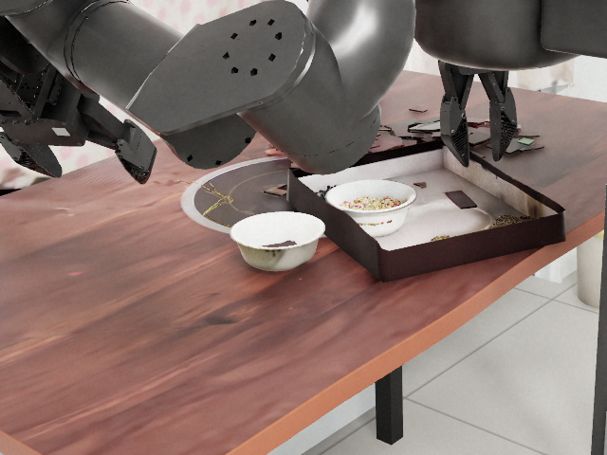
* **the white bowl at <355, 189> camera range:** 4.7 feet
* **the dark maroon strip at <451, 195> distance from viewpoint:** 4.9 feet
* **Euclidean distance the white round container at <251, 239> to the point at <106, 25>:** 1.7 feet
